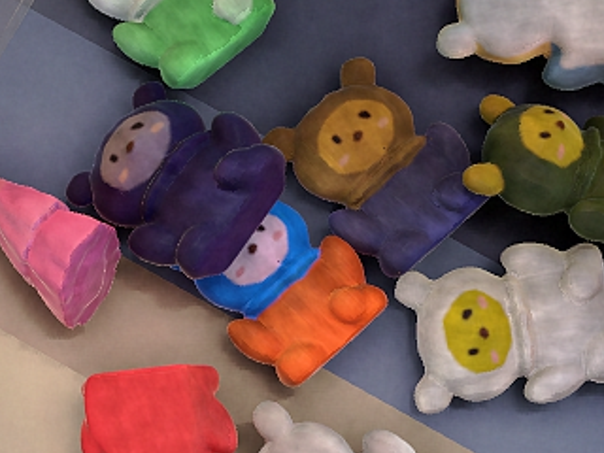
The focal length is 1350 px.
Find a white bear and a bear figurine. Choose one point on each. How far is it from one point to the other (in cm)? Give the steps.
White bear: pixel (557, 340), depth ~ 34.7 cm
Bear figurine: pixel (336, 151), depth ~ 35.2 cm
Offset in the image plane ~ 7.5 cm
Depth offset = 35.2 - 34.7 = 0.5 cm
Total distance = sqrt(offset in the image plane**2 + depth offset**2) = sqrt(7.5**2 + 0.5**2) = 7.5 cm
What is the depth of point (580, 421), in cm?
36.0
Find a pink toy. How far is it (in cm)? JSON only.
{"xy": [38, 233], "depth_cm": 34.3}
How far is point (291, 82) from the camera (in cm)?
37.2
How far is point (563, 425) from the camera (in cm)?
36.0
